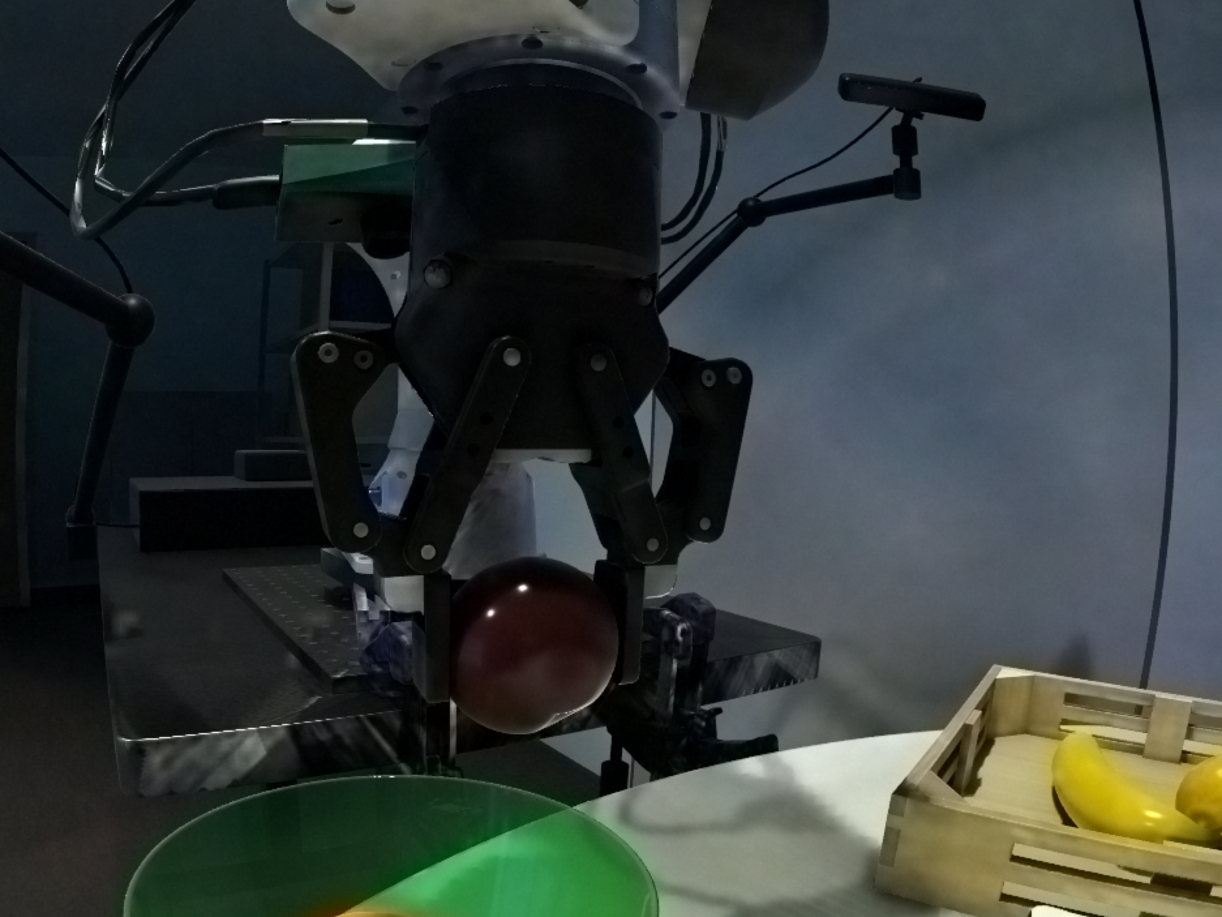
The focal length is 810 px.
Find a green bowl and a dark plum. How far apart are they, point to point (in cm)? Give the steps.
Green bowl: at (464, 856), depth: about 28.2 cm
Dark plum: at (509, 634), depth: about 22.0 cm
Offset across the image: about 9.2 cm
Depth offset = 28.2 - 22.0 = 6.2 cm
Straight-line distance = sqrt(offset across the image^2 + depth offset^2) = sqrt(9.2^2 + 6.2^2) = 11.1 cm
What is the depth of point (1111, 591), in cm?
103.0
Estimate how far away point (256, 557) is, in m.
1.073
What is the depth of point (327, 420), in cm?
20.3
